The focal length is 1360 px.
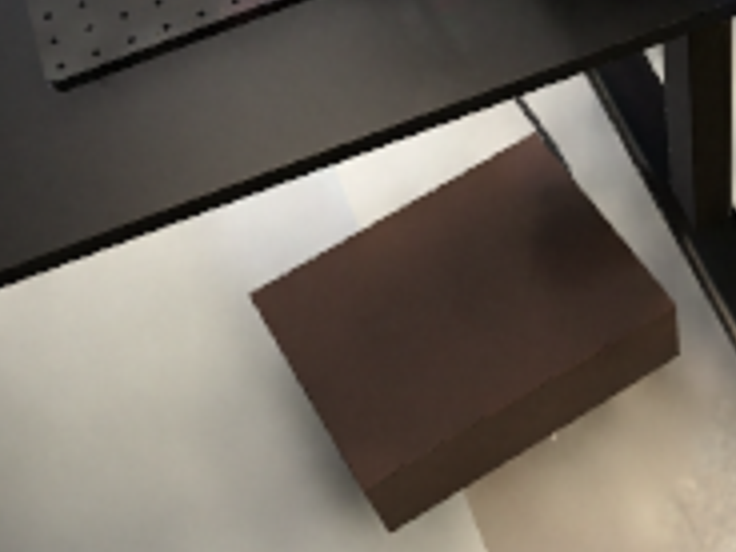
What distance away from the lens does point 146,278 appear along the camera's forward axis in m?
1.849

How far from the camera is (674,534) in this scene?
1.489 m

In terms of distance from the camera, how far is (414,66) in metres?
0.899

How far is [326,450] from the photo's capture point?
165.1 cm

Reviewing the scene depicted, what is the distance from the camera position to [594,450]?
1564mm

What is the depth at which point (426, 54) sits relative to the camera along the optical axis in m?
0.902

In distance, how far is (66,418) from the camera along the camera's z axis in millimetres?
1765

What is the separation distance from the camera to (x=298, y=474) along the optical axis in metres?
1.644

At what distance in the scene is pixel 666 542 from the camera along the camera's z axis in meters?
1.487
